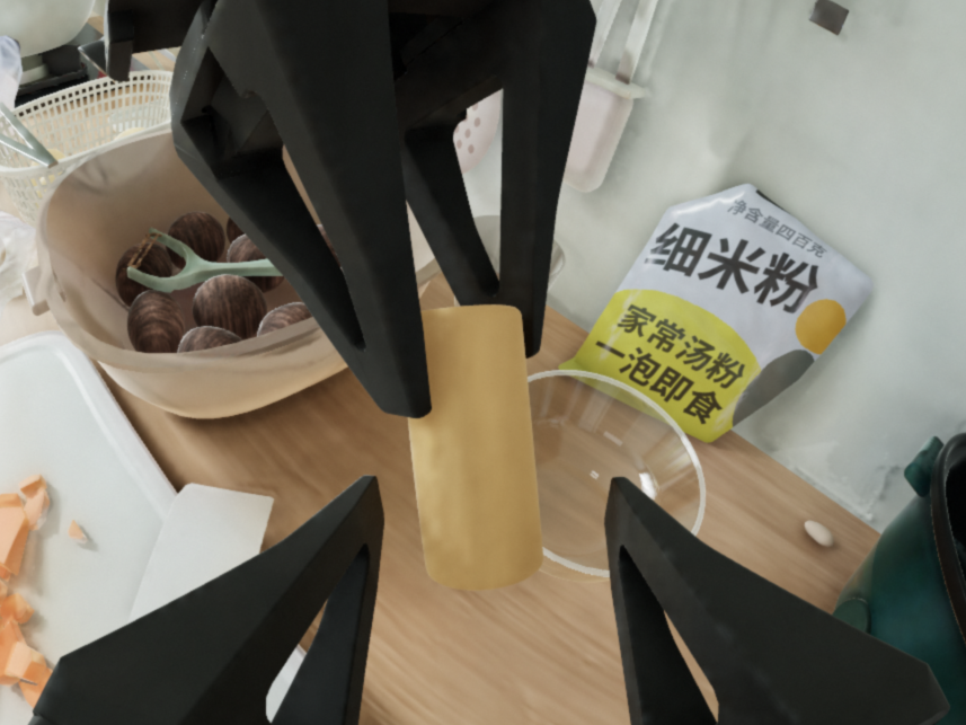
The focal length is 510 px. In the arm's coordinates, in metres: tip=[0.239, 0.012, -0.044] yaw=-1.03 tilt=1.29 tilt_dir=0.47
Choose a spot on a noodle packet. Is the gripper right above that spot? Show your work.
Noodle packet: pixel (692, 343)
Spot straight below the gripper: (481, 523)
Gap right in the picture ~ 0.156 m
Gap up in the picture ~ 0.180 m
Picture right, in the arm's axes = (cos(yaw), sin(yaw)) = (cos(-1.03), sin(-1.03)) = (0.515, -0.857)
Picture up, in the arm's axes = (-sin(yaw), cos(yaw)) = (0.857, 0.515)
Move = gap right * picture right + gap up * picture up = 0.156 * (0.515, -0.857) + 0.180 * (0.857, 0.515) = (0.235, -0.041) m
Target = tip + move = (0.239, 0.012) + (0.235, -0.041) = (0.474, -0.029) m
Length of the move = sqrt(0.235**2 + (-0.041)**2) = 0.239 m
Lined up (within 0.02 m)? 0.239 >= 0.02, so no
